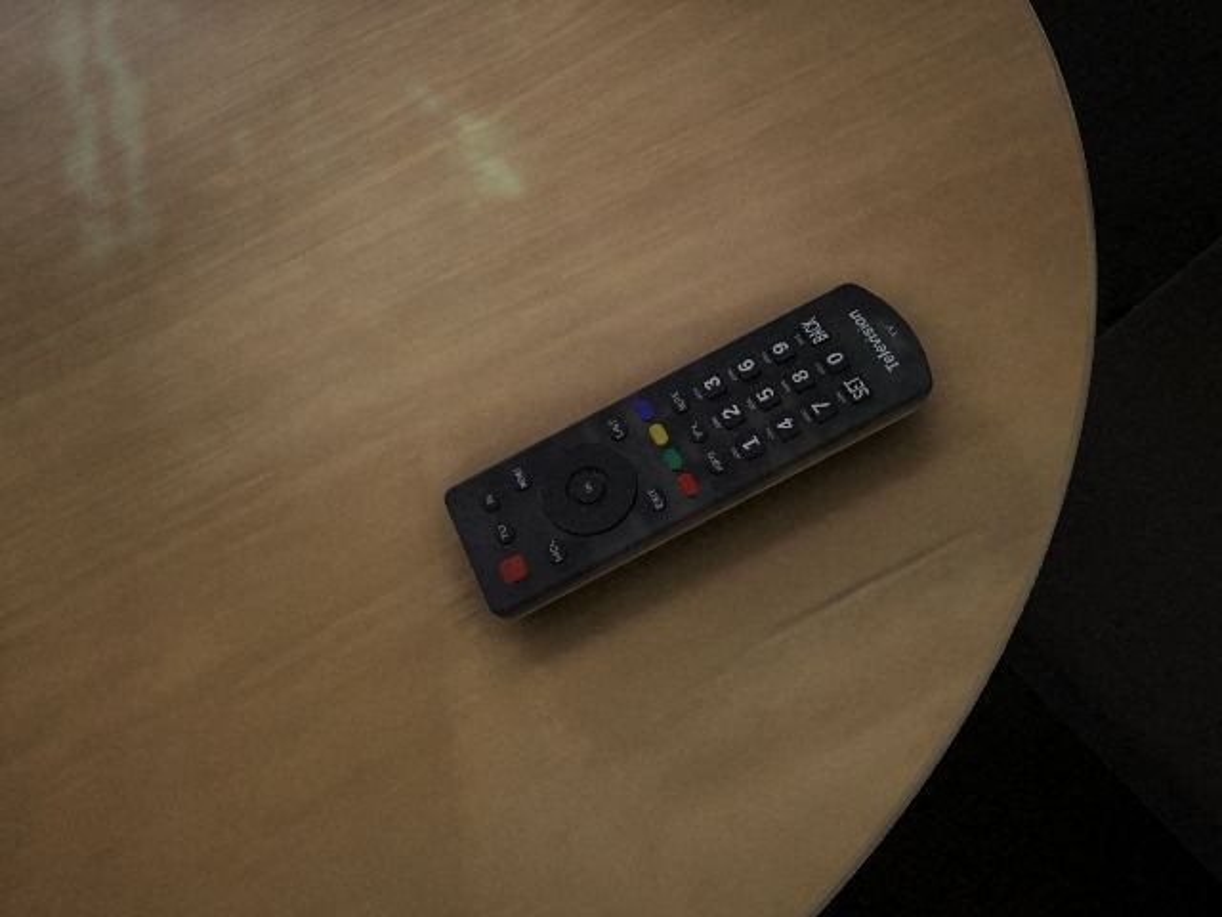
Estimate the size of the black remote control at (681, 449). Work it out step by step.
Real size ≈ 15.9 cm
Endpoints: (469, 561), (912, 329)
Size in pixels = √((912 - 469)² + (561 - 329)²) = 500 px
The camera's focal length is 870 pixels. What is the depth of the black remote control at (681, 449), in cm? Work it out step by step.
Depth = focal length · real size / size in pixels = 870 · 15.9 / 500 = 27.7 cm
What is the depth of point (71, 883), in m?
0.28
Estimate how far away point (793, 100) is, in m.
0.36
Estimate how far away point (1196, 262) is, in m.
0.60
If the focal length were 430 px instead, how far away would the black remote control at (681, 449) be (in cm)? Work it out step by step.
Depth = focal length · real size / size in pixels = 430 · 15.9 / 500 = 13.7 cm
